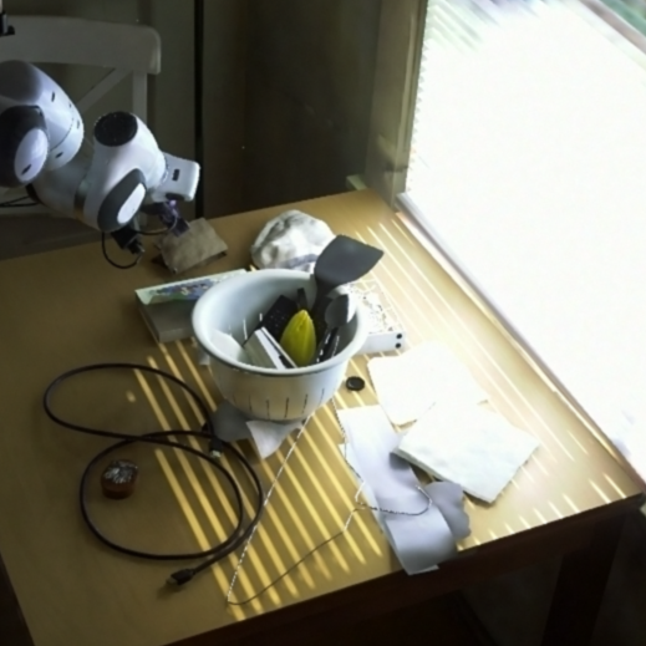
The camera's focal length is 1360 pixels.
Between the long pale strip at (397, 489) and the thin white sheet at (421, 387), what's the distance?
Answer: Around 0.24 meters.
What depth would a depth sensor at the camera report for the surface at (255, 407)?
Answer: Around 2.02 meters.
Is the long pale strip at (397, 489) less than 3.7 meters from the camera?
Answer: Yes.
Of the coiled cable at (179, 575) and the thin white sheet at (421, 387), which one is farther from the camera?
Answer: The thin white sheet.
Next: the surface at (630, 606) or the surface at (367, 593), which is closer to the camera?
Answer: The surface at (367, 593).
How far into the scene is the scrap at (232, 423), counting from the camera?
Answer: Around 2.08 meters.
Find the depth of the surface at (108, 472).
Answer: Around 1.95 meters.
